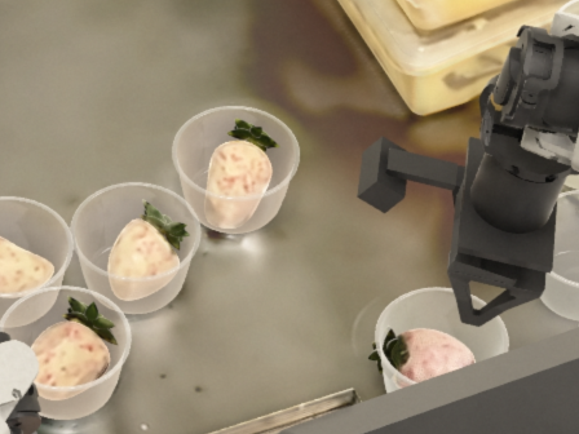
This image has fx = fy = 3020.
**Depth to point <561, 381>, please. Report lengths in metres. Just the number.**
1.26

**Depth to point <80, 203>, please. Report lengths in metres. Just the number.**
2.38

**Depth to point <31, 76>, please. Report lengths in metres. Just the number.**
2.47

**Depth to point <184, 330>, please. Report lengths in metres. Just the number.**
2.30

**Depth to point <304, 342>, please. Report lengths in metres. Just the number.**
2.30

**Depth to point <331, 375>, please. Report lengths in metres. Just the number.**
2.28

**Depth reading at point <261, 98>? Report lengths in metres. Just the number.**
2.46

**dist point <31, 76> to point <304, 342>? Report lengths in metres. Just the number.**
0.35

